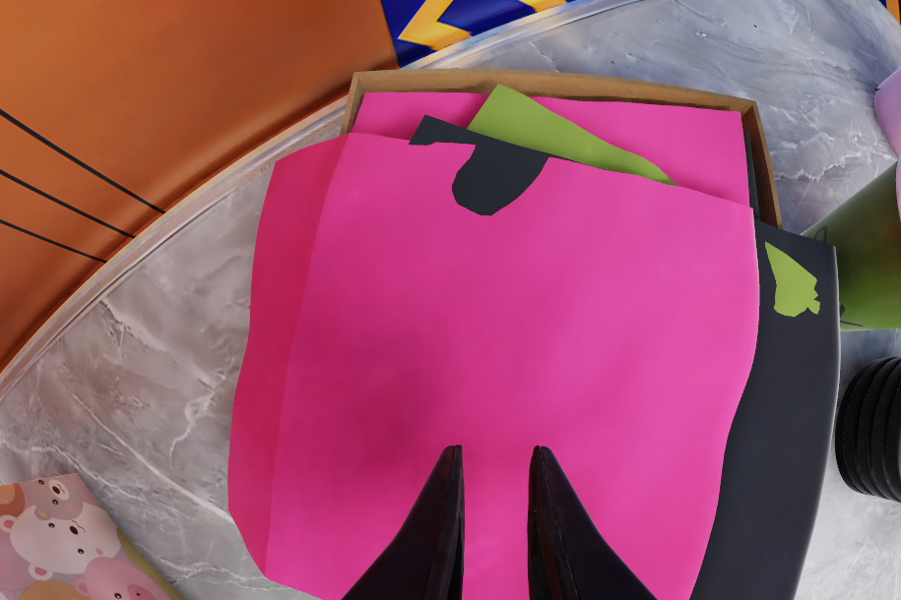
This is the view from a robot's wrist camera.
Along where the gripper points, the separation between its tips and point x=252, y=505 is 1.4 centimeters.
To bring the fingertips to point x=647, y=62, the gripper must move 9.8 centimeters to the right, 9.1 centimeters up and 22.8 centimeters forward.
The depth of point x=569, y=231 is 15.0 centimeters.
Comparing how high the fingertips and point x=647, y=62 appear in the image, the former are lower.
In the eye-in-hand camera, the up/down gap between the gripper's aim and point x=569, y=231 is 2.9 centimeters up.
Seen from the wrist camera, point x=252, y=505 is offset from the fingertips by 9.6 centimeters to the left.
